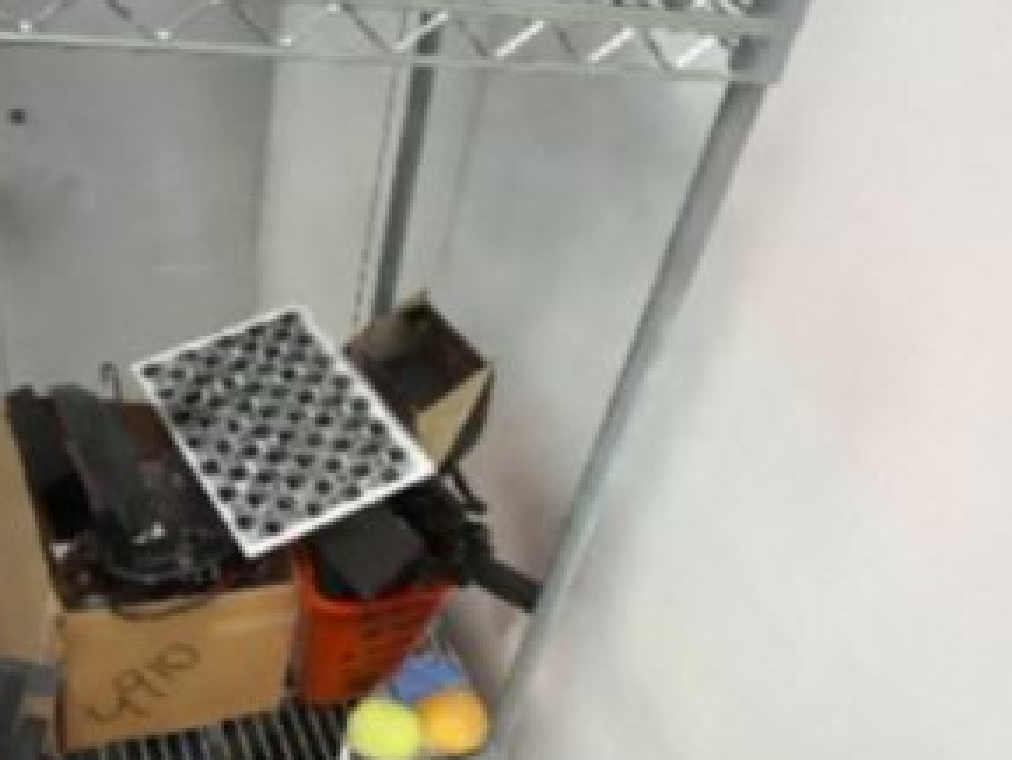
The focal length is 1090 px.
the depth at the black equipment?
(A) 1965 millimeters
(B) 1024 millimeters
(C) 3770 millimeters
(D) 534 millimeters
(B)
Checking: how far is the checkered calibration board located at <285, 394> from my camera right now?
(A) 1119 millimeters
(B) 600 millimeters
(A)
Give your best guess for how wide the checkered calibration board located at <285, 394> is.
(A) 110 millimeters
(B) 368 millimeters
(C) 201 millimeters
(C)
